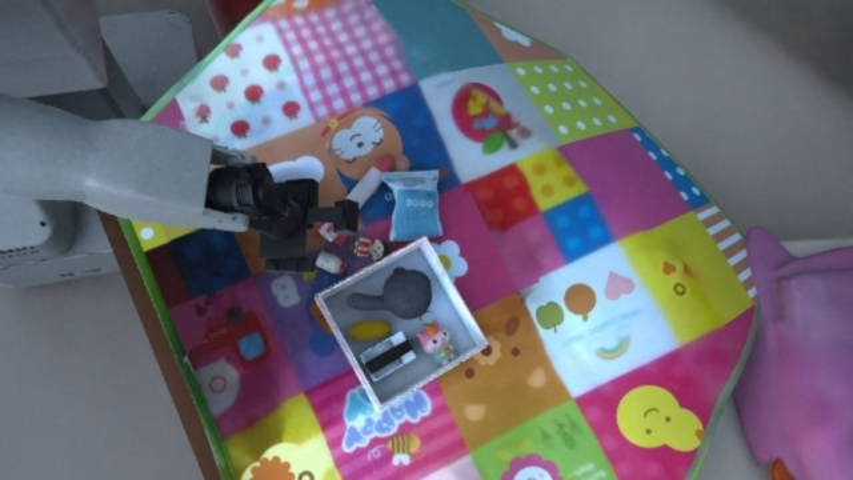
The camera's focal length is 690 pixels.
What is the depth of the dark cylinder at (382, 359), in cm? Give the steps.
Real span: about 7.6 cm
Edges: (367, 369), (410, 343)
Span in pixels = sqrt((410 - 367)^2 + (369 - 343)^2) = 50 px
Depth = focal length * real span / span in pixels = 690 * 7.6 / 50 = 104.9 cm
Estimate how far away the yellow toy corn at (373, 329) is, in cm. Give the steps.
Real span: about 6.8 cm
Edges: (348, 333), (391, 327)
Span in pixels = sqrt((391 - 348)^2 + (333 - 327)^2) = 43 px
Depth = focal length * real span / span in pixels = 690 * 6.8 / 43 = 109.1 cm
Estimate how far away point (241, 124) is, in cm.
114.7
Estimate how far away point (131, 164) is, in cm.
72.8
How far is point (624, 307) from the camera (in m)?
1.154
